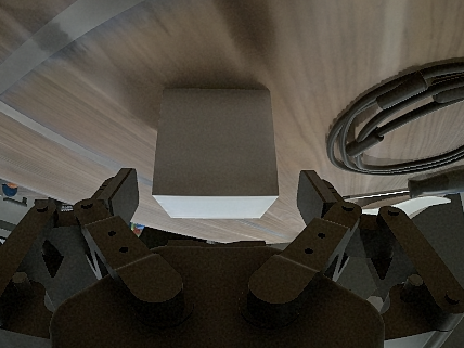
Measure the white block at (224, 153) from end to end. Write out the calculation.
Real span: about 6.4 cm
Edges: (155, 153), (276, 153)
Span in the image = 276 - 155 = 121 px
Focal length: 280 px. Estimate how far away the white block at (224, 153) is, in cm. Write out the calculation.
Distance from the camera = focal length * real span / span in the image = 280 * 6.4 / 121 = 14.8 cm
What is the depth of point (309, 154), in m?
0.26
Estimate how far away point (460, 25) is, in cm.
10.9
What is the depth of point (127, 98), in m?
0.17
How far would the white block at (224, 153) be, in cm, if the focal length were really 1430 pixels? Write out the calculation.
Distance from the camera = focal length * real span / span in the image = 1430 * 6.4 / 121 = 75.6 cm
